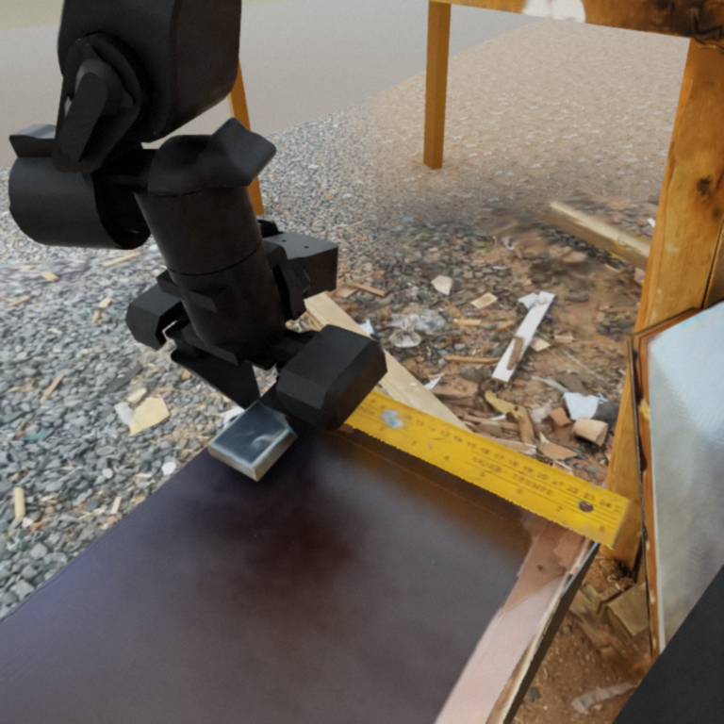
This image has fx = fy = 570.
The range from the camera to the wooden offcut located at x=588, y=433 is 114.7 cm.
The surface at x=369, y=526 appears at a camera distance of 37.8 cm.
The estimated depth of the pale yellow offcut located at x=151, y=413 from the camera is 130.0 cm.
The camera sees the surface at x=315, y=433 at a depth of 44.2 cm.
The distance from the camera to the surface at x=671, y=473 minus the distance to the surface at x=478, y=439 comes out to 22.5 cm.
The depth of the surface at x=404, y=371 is 122.3 cm.
